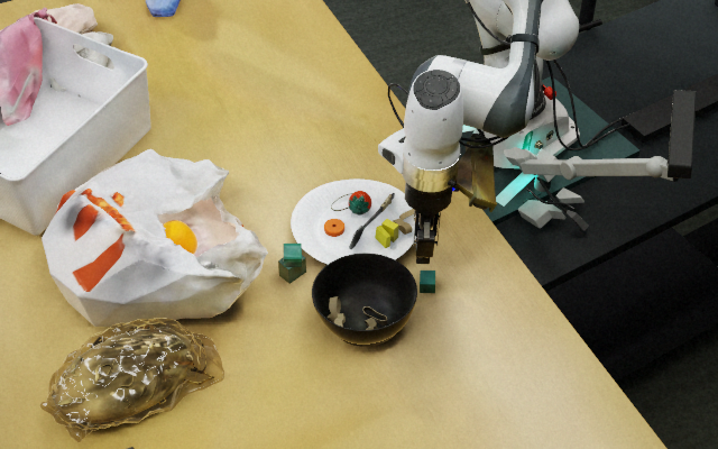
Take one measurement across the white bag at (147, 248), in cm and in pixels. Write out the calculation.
Physical size ~ 31.7 cm
Edge pixels: (60, 291), (226, 210)
Size in pixels = sqrt((226 - 60)**2 + (291 - 210)**2) = 185 px
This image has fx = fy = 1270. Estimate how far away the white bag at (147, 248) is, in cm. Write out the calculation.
Distance = focal length * physical size / size in pixels = 1270 * 31.7 / 185 = 217.6 cm
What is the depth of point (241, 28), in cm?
264.1
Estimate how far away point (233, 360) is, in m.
2.023
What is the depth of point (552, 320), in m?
2.086
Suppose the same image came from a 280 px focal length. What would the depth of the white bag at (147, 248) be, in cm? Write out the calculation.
Distance = focal length * physical size / size in pixels = 280 * 31.7 / 185 = 48.0 cm
